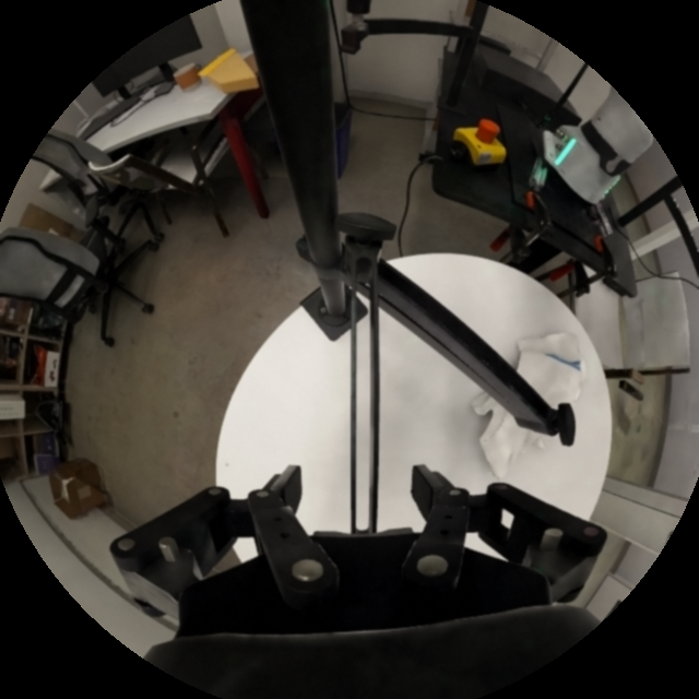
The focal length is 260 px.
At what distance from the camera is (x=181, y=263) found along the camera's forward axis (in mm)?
1161

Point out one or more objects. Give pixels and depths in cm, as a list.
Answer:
- desk chair (76, 261): 61.2 cm
- black rod stand (305, 145): 8.5 cm
- emergency stop box (478, 142): 30.3 cm

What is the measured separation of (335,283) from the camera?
26.0cm

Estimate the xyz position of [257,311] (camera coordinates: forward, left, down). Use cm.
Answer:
(112.7, 42.8, -17.5)

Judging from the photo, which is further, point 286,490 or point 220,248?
point 220,248

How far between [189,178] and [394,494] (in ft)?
4.460

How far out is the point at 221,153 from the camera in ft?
2.719

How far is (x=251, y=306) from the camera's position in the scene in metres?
1.131

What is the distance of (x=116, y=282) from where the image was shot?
1008 millimetres

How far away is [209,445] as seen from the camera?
105.6 centimetres

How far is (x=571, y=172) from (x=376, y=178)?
3.789 ft

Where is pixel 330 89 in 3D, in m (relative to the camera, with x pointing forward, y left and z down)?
(0.062, 0.007, -0.100)

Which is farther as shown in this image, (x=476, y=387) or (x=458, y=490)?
(x=476, y=387)

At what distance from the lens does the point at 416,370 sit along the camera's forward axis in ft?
1.293

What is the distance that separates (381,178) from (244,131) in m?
0.786

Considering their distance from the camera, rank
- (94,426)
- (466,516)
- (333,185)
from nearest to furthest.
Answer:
(466,516) → (333,185) → (94,426)

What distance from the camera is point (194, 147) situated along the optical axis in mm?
659

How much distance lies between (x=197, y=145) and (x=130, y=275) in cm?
99.1
